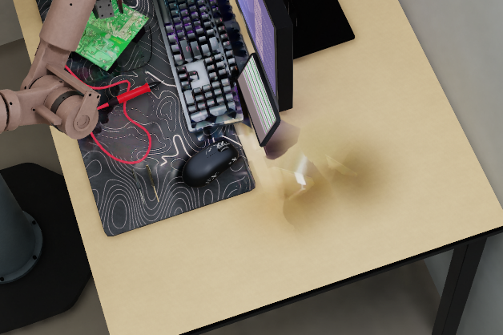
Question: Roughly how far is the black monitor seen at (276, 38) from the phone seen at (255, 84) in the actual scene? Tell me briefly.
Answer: ~0.22 m

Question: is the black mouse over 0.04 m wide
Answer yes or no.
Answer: Yes

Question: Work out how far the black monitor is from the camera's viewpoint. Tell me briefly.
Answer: Roughly 1.87 m.

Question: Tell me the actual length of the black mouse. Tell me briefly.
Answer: 0.12 m.

